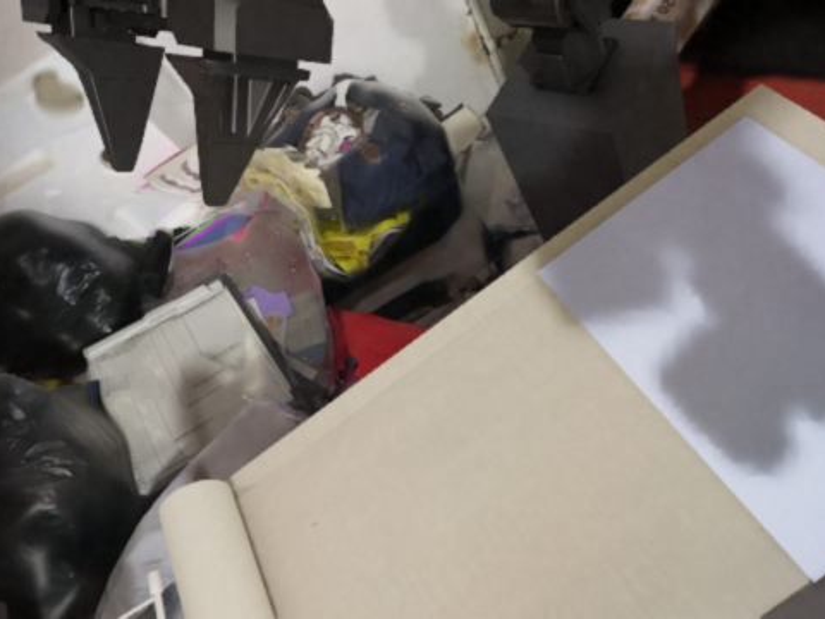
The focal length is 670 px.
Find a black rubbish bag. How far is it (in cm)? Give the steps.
Location: (45, 310)
Endpoints: (42, 211), (42, 373)
Size in the image = 373 - 211 = 162 px
Real size ≈ 29.1 cm
Depth = focal length × real size / size in the image = 670 × 29.1 / 162 = 120.4 cm
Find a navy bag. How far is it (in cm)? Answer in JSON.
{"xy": [361, 164], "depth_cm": 120.8}
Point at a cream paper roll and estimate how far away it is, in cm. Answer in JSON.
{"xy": [196, 516], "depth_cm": 51.0}
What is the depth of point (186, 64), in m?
0.28
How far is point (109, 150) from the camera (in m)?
0.37
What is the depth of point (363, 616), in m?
0.48
